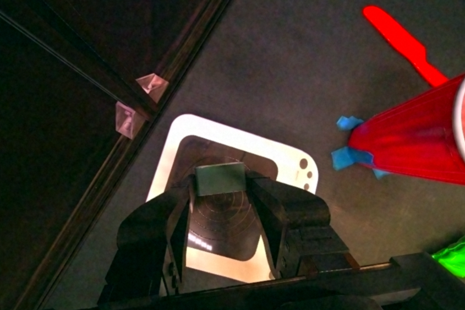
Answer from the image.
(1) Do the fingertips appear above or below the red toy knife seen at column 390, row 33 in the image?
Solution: below
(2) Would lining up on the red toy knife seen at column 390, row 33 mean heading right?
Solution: yep
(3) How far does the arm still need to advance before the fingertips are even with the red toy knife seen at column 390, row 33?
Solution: 0.145 metres
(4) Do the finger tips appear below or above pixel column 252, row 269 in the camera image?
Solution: above
